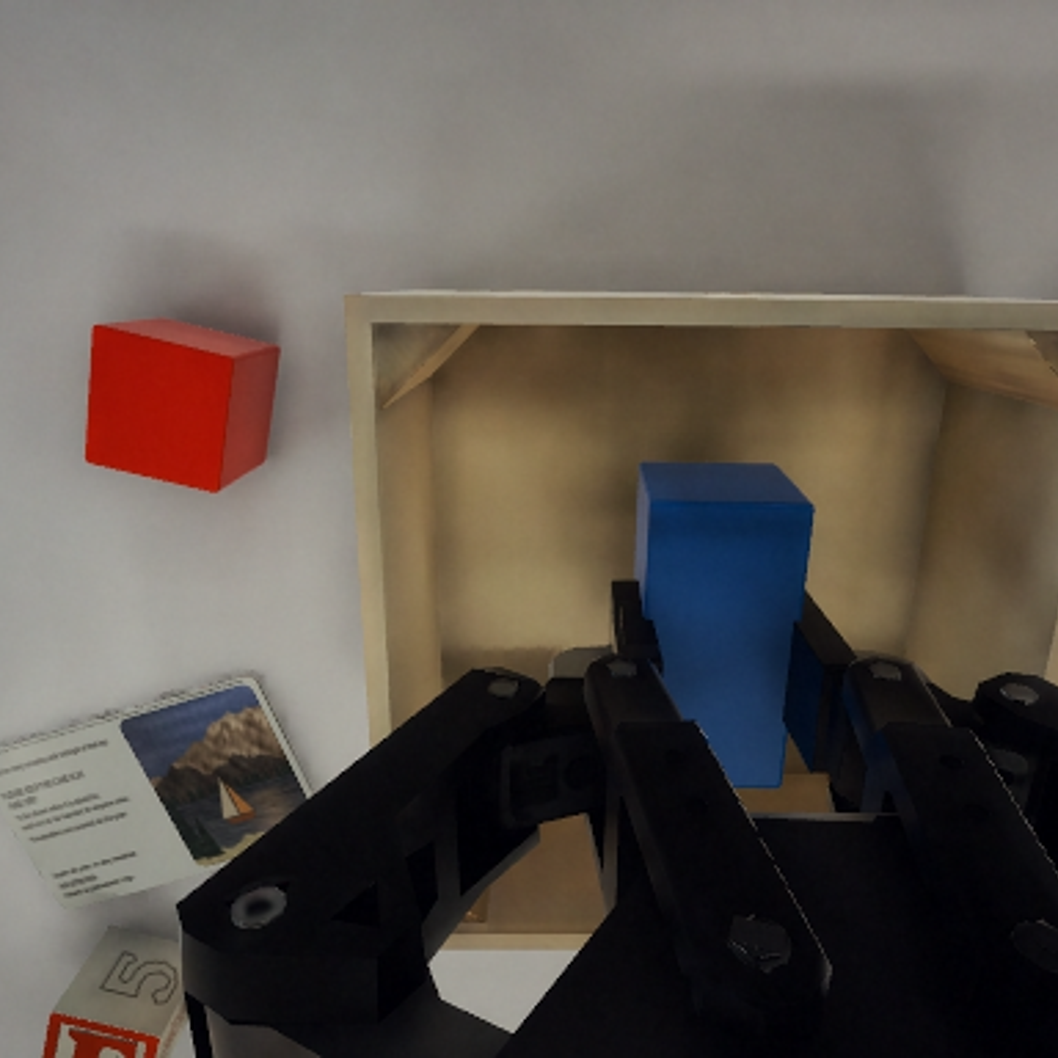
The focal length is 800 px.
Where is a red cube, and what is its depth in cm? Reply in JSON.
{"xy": [183, 387], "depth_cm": 16.2}
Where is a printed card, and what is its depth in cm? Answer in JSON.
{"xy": [210, 800], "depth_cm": 22.5}
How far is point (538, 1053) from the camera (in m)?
0.067
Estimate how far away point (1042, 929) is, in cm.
7.0
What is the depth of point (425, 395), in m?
0.180
